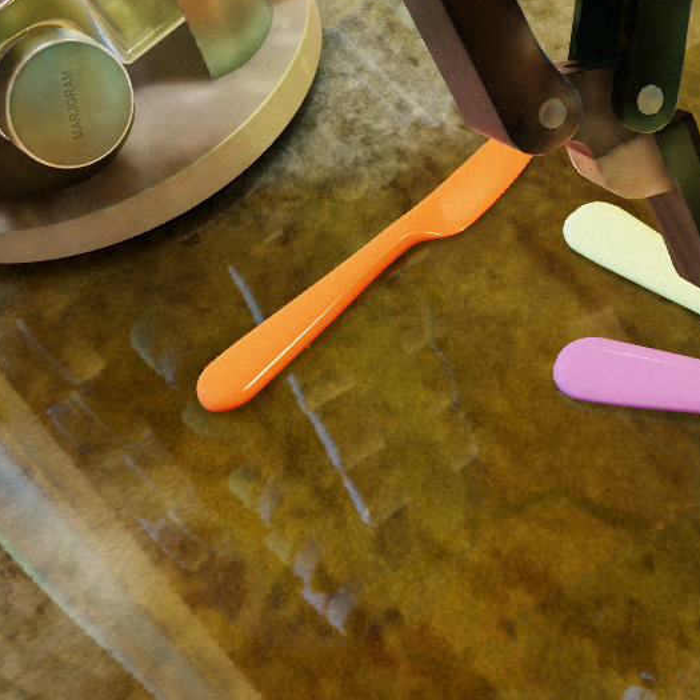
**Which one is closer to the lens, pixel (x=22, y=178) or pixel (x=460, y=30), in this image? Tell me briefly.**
In the depth comparison of pixel (x=22, y=178) and pixel (x=460, y=30), the closer one is pixel (x=460, y=30).

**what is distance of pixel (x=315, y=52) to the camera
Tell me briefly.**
The camera sees pixel (x=315, y=52) at a depth of 547 millimetres.

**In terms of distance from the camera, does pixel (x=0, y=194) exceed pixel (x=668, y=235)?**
yep

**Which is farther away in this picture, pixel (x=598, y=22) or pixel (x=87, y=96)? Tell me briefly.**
Of pixel (x=598, y=22) and pixel (x=87, y=96), the one farther from the camera is pixel (x=87, y=96).

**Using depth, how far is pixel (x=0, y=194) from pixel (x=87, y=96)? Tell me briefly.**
From pixel (x=0, y=194) to pixel (x=87, y=96) it is 71 millimetres.

